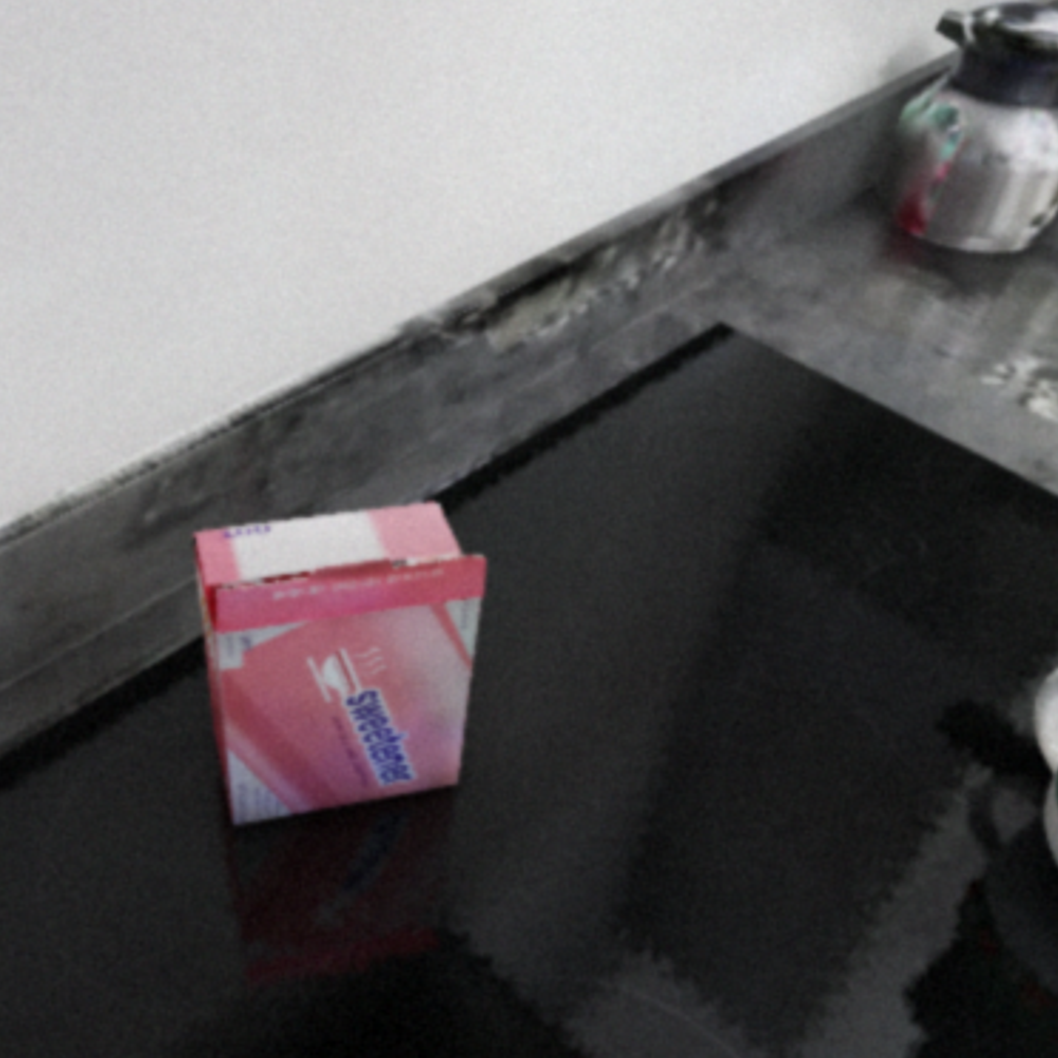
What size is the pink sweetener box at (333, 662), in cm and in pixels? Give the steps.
True span ≈ 12.6 cm
Edge pixels: (208, 678), (474, 646)
Span in pixels = sqrt((474 - 208)^2 + (678 - 646)^2) = 268 px
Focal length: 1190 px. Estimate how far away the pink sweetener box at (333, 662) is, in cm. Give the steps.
Depth = focal length * true span / span in pixels = 1190 * 12.6 / 268 = 55.9 cm
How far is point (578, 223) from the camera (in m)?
0.902
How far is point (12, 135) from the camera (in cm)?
53.6
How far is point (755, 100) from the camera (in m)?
0.992
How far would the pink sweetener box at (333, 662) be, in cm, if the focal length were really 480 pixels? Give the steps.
Depth = focal length * true span / span in pixels = 480 * 12.6 / 268 = 22.6 cm
